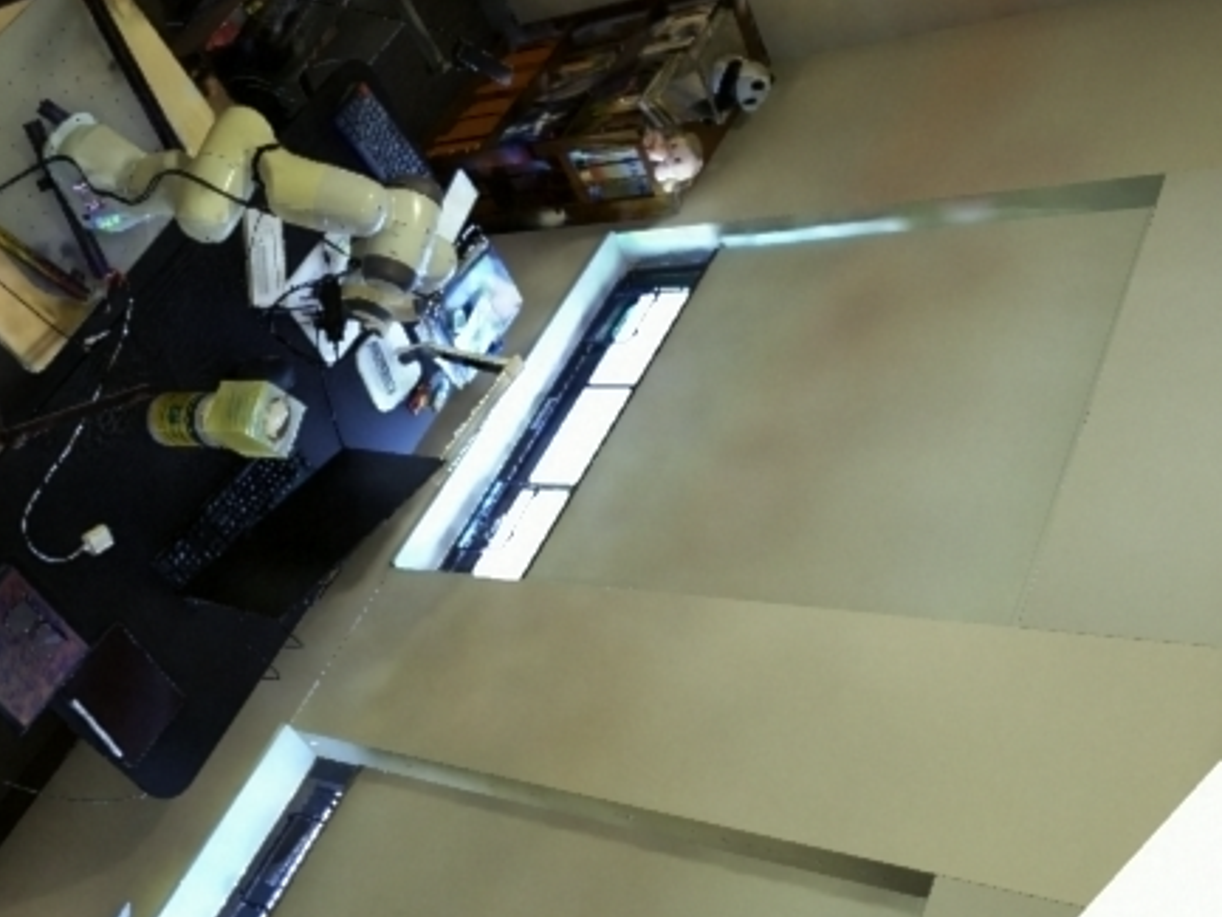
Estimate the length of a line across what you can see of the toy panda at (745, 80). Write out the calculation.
Real size ≈ 17.7 cm
Opposite edges: (712, 84), (775, 78)
Size in pixels = √((775 - 712)² + (84 - 78)²) = 63 px
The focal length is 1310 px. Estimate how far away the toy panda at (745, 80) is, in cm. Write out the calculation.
Depth = focal length · real size / size in pixels = 1310 · 17.7 / 63 = 368.0 cm
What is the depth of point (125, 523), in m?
2.629
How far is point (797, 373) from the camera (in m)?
3.086
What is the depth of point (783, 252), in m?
3.465
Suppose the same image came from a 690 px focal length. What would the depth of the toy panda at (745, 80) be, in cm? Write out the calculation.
Depth = focal length · real size / size in pixels = 690 · 17.7 / 63 = 193.9 cm
